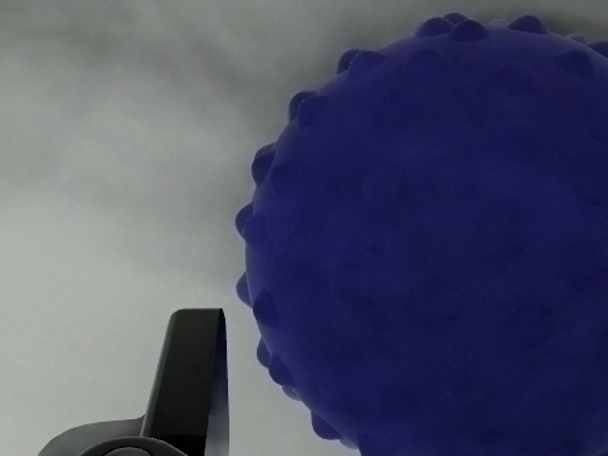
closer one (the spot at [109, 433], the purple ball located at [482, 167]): spot at [109, 433]
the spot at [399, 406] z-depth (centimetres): 17.6
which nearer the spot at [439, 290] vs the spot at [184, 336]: spot at [184, 336]
